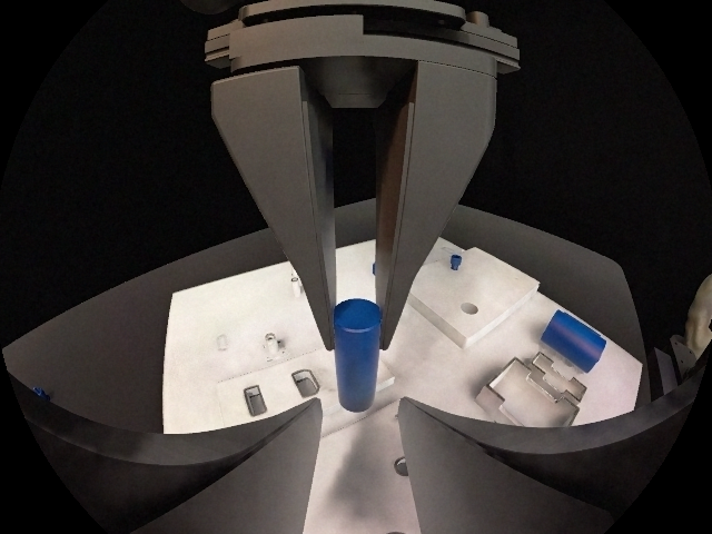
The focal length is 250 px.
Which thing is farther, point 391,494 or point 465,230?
point 465,230

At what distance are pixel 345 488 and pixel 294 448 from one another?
0.081 m

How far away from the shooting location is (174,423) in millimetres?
116

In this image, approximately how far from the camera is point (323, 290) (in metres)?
0.064

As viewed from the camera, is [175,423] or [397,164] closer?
[397,164]

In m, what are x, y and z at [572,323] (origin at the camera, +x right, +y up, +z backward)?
(0.182, -0.047, -0.152)

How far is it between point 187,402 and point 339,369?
5.58 inches

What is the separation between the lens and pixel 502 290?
0.752 ft

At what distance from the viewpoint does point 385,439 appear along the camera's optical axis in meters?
0.116

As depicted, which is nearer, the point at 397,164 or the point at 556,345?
the point at 397,164

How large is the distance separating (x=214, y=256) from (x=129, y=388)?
9.59 inches

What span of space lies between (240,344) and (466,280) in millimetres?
227

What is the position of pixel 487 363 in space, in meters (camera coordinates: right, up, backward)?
(0.104, -0.076, -0.169)

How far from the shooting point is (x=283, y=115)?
0.141 feet

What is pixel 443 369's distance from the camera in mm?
168

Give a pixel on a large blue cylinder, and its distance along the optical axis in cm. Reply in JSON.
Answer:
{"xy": [573, 340], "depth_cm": 14.4}

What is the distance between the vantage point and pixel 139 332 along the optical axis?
0.194 m

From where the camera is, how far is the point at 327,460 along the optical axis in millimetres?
106
